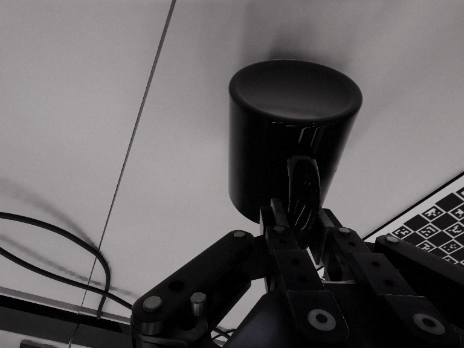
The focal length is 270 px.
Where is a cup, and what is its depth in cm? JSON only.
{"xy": [277, 148], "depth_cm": 15.4}
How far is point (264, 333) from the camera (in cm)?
7.2
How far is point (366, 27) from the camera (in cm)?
20.3
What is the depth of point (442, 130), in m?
0.251
